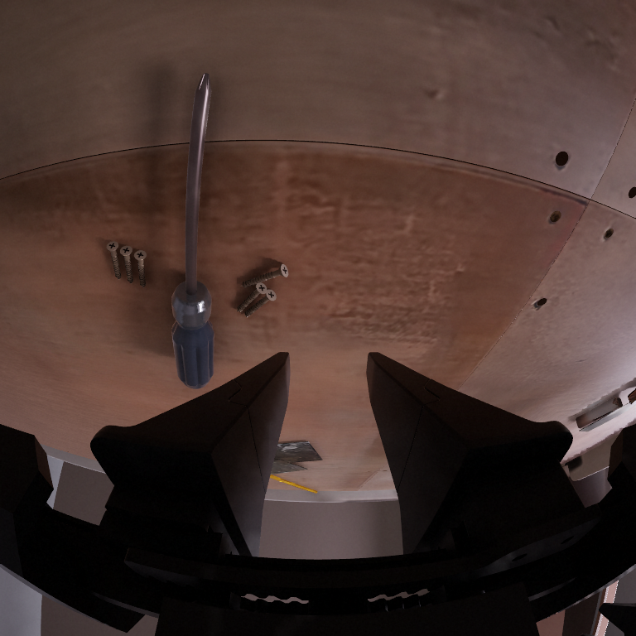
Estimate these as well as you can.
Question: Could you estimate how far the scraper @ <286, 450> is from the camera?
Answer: ~0.420 meters

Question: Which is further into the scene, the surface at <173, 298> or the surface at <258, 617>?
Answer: the surface at <173, 298>

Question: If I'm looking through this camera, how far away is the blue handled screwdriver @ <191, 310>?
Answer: ~0.161 meters

